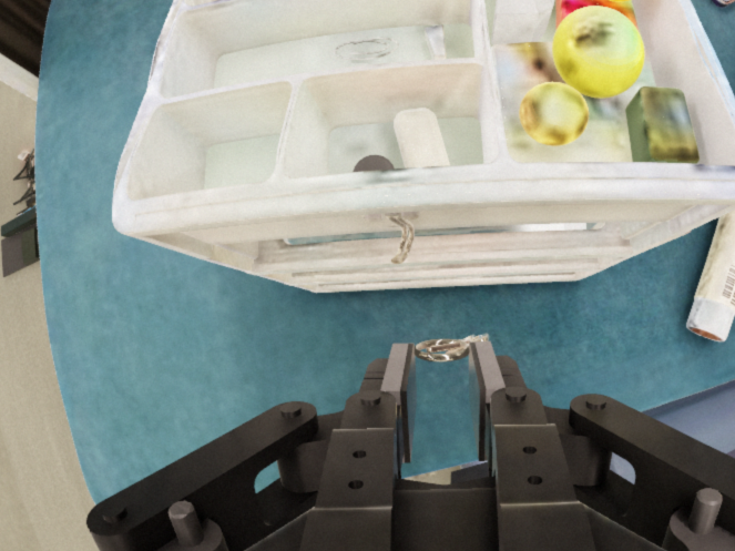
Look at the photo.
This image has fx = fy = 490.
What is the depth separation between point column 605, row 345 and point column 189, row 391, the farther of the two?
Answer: 5.7 centimeters
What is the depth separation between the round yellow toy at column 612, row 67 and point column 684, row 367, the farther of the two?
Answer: 19.4 centimeters
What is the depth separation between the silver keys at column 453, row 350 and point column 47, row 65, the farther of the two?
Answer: 31.8 centimeters
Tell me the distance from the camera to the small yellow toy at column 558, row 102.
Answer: 14.3 centimeters
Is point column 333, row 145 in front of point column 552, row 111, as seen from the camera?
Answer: no
